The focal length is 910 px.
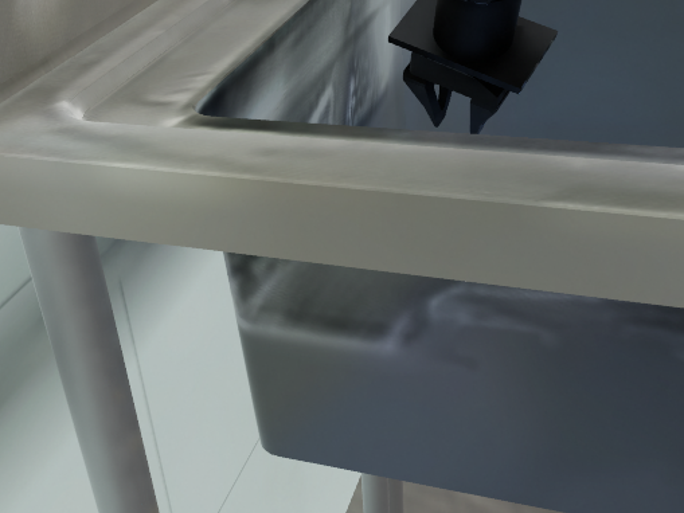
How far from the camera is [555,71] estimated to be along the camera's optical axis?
838 millimetres

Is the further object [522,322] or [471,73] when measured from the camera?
[471,73]

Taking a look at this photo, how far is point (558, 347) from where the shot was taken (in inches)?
19.00

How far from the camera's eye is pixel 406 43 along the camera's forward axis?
64.4cm

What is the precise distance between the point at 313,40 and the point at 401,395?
268mm

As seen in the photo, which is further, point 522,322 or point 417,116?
point 417,116

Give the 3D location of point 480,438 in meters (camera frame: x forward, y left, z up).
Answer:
(0.537, -0.081, -0.107)

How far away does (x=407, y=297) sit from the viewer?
0.495 meters

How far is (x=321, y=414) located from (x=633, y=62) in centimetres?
45.5

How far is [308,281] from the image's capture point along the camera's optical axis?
511 mm

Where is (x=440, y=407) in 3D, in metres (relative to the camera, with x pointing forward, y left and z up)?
(0.533, -0.057, -0.088)

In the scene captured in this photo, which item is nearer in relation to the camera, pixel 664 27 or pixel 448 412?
pixel 448 412

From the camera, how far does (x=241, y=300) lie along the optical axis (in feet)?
1.758

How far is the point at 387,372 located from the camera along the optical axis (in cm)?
53.0

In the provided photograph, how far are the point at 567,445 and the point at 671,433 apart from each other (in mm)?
57

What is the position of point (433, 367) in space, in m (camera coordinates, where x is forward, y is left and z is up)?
(0.517, -0.052, -0.063)

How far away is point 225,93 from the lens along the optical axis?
0.520m

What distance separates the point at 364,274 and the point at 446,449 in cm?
13.0

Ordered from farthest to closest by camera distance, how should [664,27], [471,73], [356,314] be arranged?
[664,27] > [471,73] > [356,314]

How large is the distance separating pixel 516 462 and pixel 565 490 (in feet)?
0.108

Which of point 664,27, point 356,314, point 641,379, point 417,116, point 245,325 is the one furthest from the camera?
point 417,116

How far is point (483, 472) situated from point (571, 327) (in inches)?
5.00

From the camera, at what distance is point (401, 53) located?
0.867 meters
